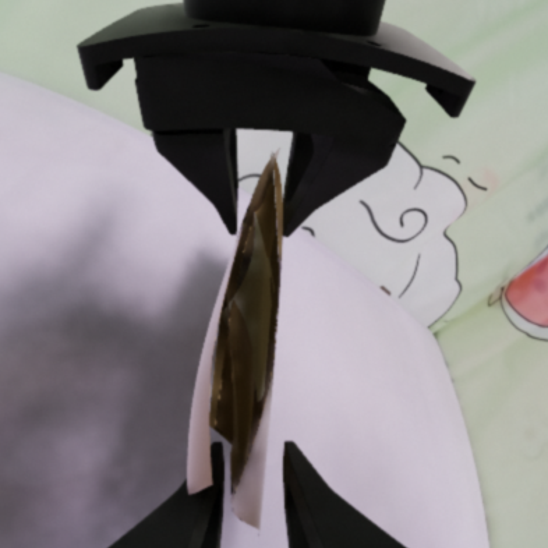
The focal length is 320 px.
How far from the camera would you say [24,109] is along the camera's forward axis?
229mm

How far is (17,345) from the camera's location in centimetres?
12.0

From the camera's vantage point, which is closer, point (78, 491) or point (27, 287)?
point (78, 491)

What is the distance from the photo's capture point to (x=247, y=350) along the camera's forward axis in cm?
11.9

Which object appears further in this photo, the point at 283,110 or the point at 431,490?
the point at 431,490

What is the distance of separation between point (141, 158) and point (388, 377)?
15.02 inches

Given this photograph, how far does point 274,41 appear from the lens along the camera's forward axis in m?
0.059

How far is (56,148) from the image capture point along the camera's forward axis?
0.745 feet

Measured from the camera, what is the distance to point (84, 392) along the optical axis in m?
0.131

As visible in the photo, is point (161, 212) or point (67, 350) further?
point (161, 212)

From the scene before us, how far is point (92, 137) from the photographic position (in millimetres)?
272

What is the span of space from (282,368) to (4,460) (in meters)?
0.203

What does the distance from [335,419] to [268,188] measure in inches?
7.58

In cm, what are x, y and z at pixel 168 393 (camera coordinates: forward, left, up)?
(16.4, 6.1, -6.7)

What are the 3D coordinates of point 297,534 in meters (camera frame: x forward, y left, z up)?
(0.070, -0.008, -0.076)

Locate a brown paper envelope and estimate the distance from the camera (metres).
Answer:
(200, 431), 0.058 metres

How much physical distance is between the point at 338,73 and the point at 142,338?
0.171m

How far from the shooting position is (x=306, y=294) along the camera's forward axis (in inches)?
13.45
